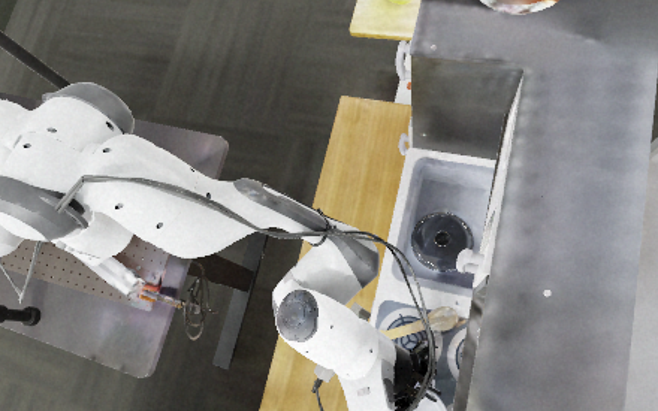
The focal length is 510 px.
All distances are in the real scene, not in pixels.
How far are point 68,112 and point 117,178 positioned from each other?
144 millimetres

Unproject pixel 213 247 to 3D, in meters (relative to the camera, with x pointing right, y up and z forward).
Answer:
(-0.147, -0.053, 0.632)

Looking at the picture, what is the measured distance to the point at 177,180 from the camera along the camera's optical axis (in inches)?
23.41

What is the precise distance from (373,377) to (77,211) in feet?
1.448

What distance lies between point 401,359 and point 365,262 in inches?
6.30

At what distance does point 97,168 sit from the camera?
561 millimetres

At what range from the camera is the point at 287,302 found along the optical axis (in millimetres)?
671

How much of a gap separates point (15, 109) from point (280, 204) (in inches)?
14.32

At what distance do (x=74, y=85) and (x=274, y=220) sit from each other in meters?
0.311

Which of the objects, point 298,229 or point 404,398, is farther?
point 404,398

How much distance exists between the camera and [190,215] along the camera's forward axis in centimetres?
60.1

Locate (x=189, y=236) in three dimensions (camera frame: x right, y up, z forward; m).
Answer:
(-0.171, -0.038, 0.609)

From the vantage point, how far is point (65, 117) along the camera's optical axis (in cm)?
60.3

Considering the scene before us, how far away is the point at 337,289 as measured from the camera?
72.5 cm

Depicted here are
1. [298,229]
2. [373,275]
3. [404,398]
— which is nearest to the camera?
[298,229]

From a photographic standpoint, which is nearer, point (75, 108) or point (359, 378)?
point (75, 108)

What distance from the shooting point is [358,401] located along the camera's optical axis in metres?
0.705

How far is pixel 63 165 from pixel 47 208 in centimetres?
5.5

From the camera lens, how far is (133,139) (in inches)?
22.98

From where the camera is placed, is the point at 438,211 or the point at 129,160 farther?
the point at 438,211

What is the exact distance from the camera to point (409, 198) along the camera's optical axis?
101.3 cm

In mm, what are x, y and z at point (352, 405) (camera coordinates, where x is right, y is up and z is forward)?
(31, -279, 709)

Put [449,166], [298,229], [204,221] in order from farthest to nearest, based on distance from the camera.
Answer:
[449,166]
[298,229]
[204,221]
